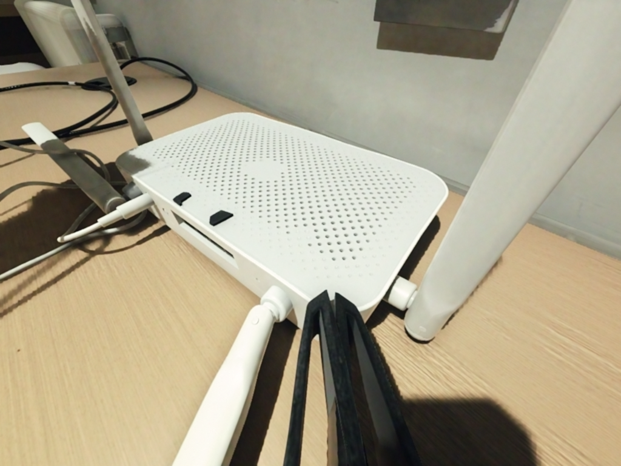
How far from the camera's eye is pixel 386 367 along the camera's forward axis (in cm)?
11.0

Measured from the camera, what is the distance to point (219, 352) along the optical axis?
115mm

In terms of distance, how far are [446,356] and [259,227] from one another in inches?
4.10

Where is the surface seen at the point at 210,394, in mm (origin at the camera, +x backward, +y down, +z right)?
(-81, 52, -32)

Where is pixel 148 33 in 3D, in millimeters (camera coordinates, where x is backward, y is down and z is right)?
(-490, -388, -316)

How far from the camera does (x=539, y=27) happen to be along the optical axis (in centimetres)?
13.6

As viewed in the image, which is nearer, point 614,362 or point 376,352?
point 376,352

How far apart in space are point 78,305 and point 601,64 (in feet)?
0.661

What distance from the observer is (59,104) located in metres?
0.367

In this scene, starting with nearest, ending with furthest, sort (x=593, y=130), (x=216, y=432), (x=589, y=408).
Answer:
(x=593, y=130), (x=216, y=432), (x=589, y=408)

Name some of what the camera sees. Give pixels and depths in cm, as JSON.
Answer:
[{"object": "white router", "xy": [288, 188], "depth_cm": 14.3}, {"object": "white plug", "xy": [126, 208], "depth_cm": 14.7}, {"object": "black cable", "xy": [63, 134], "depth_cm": 27.6}, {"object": "white cord", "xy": [58, 250], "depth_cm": 15.7}]

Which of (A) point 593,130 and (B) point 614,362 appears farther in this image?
(B) point 614,362

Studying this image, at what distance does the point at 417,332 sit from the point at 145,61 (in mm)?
757

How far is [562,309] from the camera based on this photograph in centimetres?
13.0

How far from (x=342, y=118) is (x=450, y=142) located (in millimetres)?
109

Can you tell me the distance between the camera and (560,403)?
10.0 cm

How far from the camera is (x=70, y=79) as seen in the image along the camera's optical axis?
1.546 ft

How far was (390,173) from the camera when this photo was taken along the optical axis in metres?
0.156
